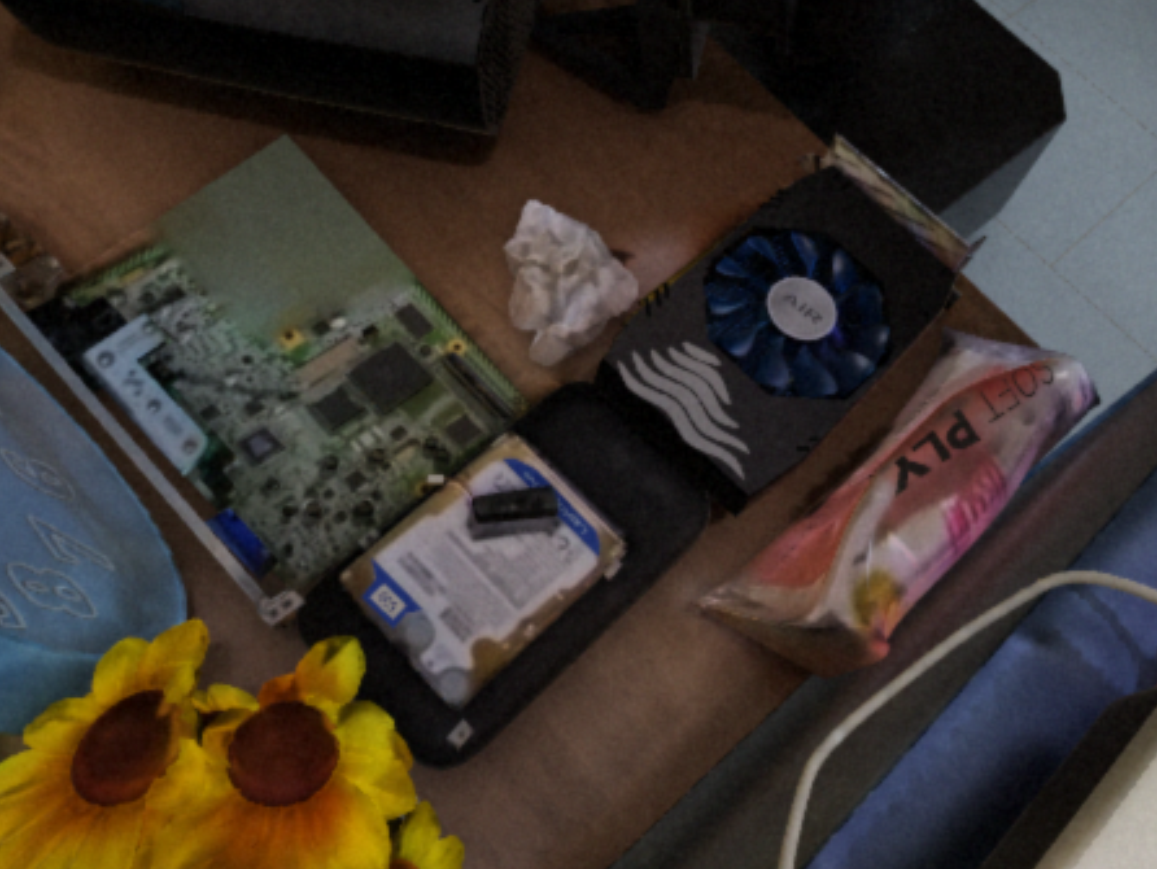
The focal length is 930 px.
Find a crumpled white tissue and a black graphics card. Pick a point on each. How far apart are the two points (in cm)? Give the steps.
Crumpled white tissue: pixel (569, 260), depth ≈ 47.8 cm
Black graphics card: pixel (745, 416), depth ≈ 40.9 cm
Difference across the image ≈ 12.0 cm
Depth difference = 47.8 - 40.9 = 6.9 cm
Total distance = sqrt(difference across the image^2 + depth difference^2) = sqrt(12.0^2 + 6.9^2) = 13.8 cm
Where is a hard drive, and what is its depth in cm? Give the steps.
Position in the image: (434, 600)
Opposite edges: (389, 640), (572, 482)
Apparent span = sqrt((572 - 389)^2 + (640 - 482)^2) = 242 px
Physical span ≈ 9.7 cm
Distance from the camera = focal length * physical span / apparent span = 930 * 9.7 / 242 = 37.3 cm
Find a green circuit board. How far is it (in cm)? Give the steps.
Position in the image: (263, 387)
Opposite edges: (124, 449), (372, 228)
Apparent span = sqrt((372 - 124)^2 + (449 - 228)^2) = 332 px
Physical span ≈ 16.1 cm
Distance from the camera = focal length * physical span / apparent span = 930 * 16.1 / 332 = 45.1 cm
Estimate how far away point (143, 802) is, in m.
0.23
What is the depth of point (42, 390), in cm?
40.7
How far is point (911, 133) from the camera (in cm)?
125.2
